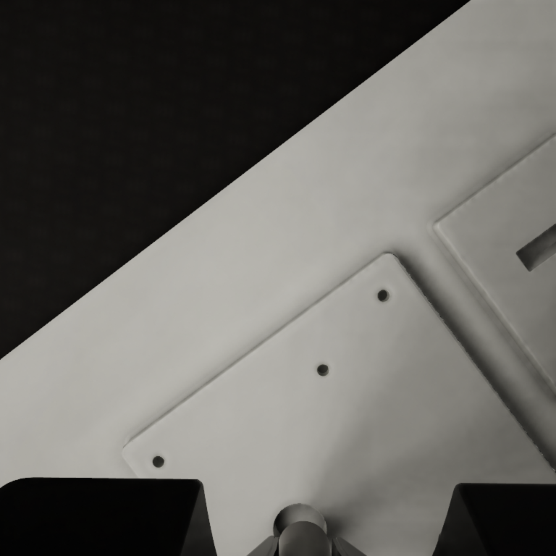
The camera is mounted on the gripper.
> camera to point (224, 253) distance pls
The picture puts point (224, 253) at a depth of 17.5 cm.
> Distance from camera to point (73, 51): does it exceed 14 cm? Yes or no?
Yes.
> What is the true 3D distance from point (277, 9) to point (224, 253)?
Point (224, 253) lies at a distance from point (277, 9) of about 8.3 cm.
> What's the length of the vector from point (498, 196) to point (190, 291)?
As the crow flies, point (498, 196) to point (190, 291) is 10.3 cm.
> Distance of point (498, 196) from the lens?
Relative to the camera, point (498, 196) sits at a depth of 16.3 cm.
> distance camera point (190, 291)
Point (190, 291) appears at a camera distance of 17.6 cm.
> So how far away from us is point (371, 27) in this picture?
The distance between the lens and point (371, 27) is 17.5 cm.
